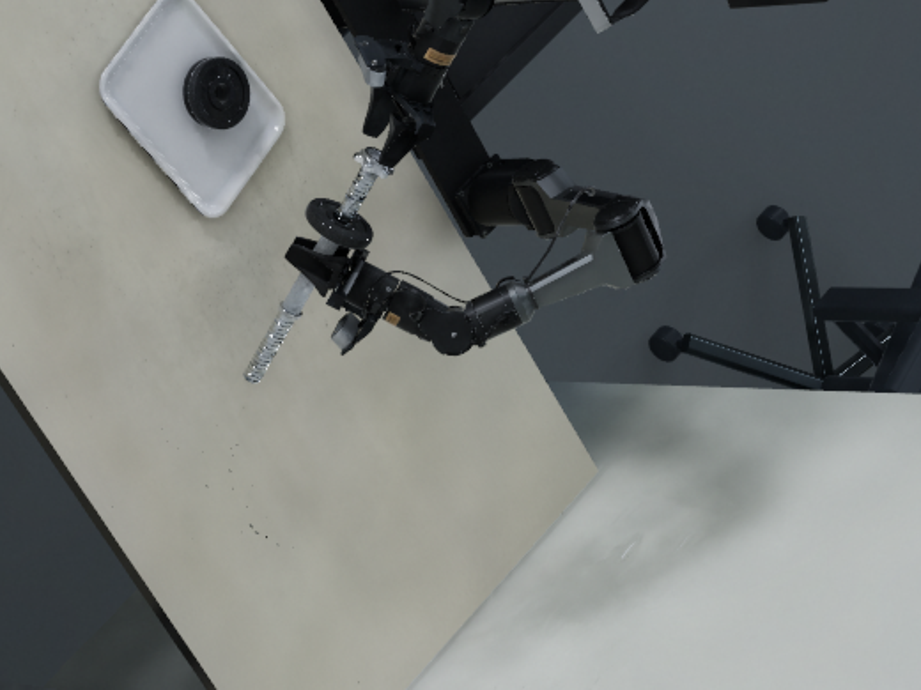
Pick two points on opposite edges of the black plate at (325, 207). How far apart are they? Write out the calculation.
True size ≈ 9.2 cm
Edge pixels: (308, 205), (370, 243)
Size in the image = √((370 - 308)² + (243 - 205)²) = 73 px
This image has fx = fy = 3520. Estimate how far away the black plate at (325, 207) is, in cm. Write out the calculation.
Distance from the camera = focal length × true size / size in the image = 3520 × 9.2 / 73 = 443.6 cm
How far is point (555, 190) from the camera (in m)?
4.717
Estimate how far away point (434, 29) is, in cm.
432.6
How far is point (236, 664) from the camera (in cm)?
462.1
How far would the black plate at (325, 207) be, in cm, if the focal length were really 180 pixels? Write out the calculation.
Distance from the camera = focal length × true size / size in the image = 180 × 9.2 / 73 = 22.7 cm
